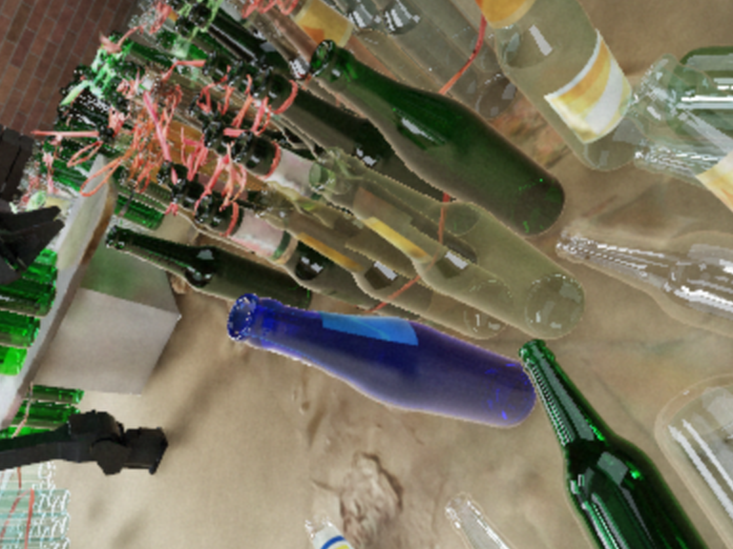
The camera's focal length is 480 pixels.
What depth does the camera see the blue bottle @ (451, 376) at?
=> About 32.4 centimetres.
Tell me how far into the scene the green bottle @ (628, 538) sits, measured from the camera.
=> About 26.5 centimetres.
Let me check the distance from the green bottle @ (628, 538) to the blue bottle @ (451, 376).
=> About 14.2 centimetres.
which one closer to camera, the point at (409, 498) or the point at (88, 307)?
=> The point at (409, 498).
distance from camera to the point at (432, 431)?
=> About 47.7 centimetres.
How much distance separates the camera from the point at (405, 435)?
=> About 50.1 centimetres.
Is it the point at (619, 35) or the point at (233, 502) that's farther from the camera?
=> The point at (233, 502).
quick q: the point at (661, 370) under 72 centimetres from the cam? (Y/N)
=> Y.
